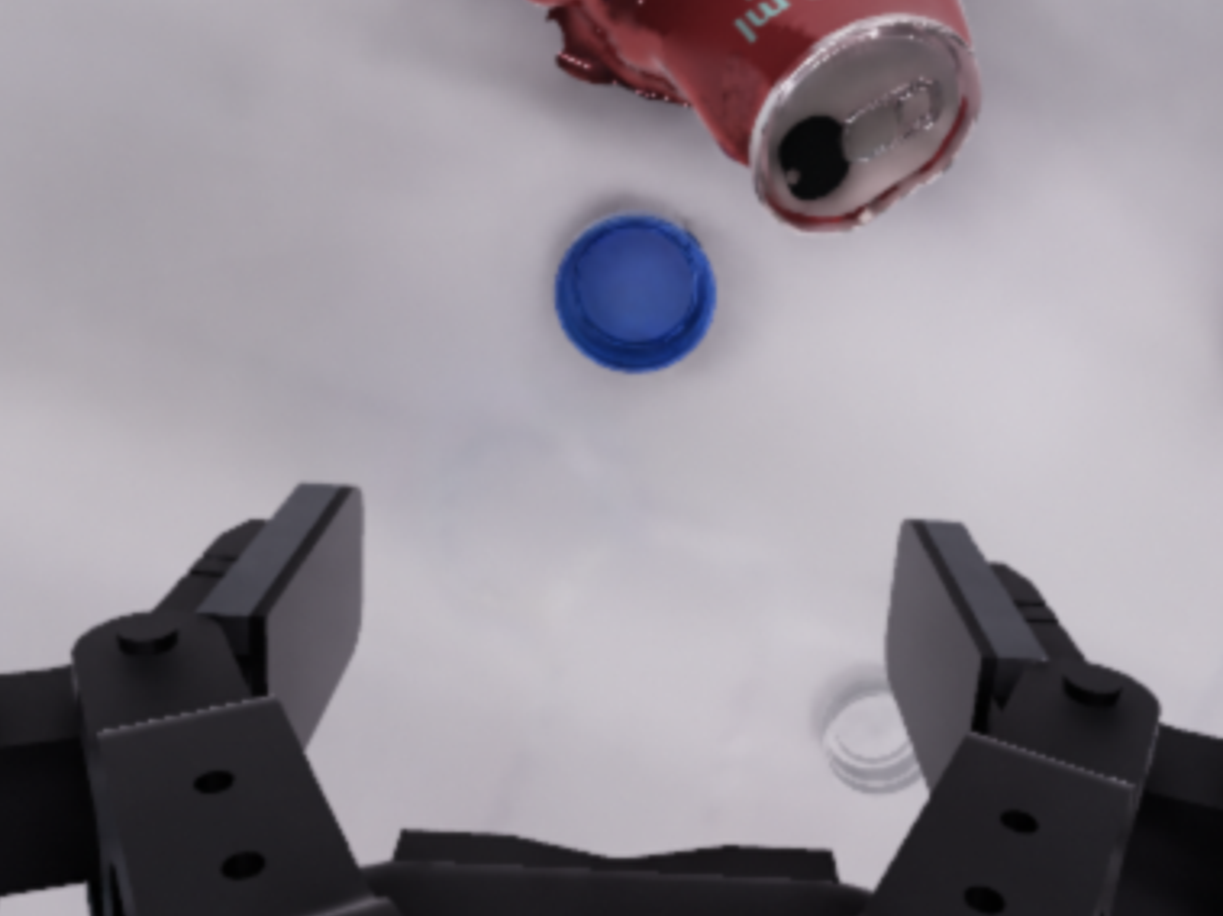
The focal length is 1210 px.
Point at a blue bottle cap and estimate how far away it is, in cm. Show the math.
Position in the image: (624, 311)
Edges: (635, 209), (635, 374)
Size in the image = 374 − 209 = 165 px
True size ≈ 4.1 cm
Distance from the camera = focal length × true size ÷ size in the image = 1210 × 4.1 ÷ 165 = 30.1 cm
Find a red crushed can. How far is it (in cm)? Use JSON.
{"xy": [785, 75], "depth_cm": 24.1}
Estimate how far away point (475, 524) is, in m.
0.33
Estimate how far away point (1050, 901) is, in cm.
7.4
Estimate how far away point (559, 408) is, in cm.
31.8
